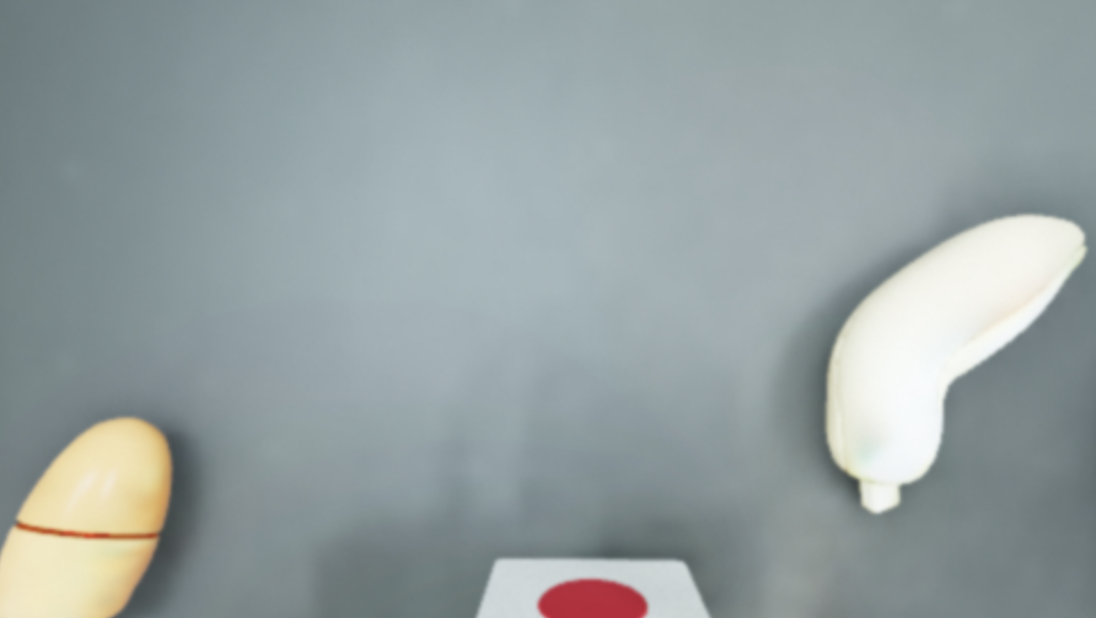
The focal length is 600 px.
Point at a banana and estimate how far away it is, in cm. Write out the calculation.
Position in the image: (873, 402)
Opposite edges: (837, 462), (1018, 216)
Size in the image = √((1018 − 837)² + (462 − 216)²) = 305 px
Actual size ≈ 7.8 cm
Depth = focal length × actual size / size in the image = 600 × 7.8 / 305 = 15.3 cm
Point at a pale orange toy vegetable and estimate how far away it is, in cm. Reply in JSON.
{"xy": [35, 594], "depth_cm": 15.4}
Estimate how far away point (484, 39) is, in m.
0.175
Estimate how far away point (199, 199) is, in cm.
18.0
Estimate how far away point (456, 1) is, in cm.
17.4
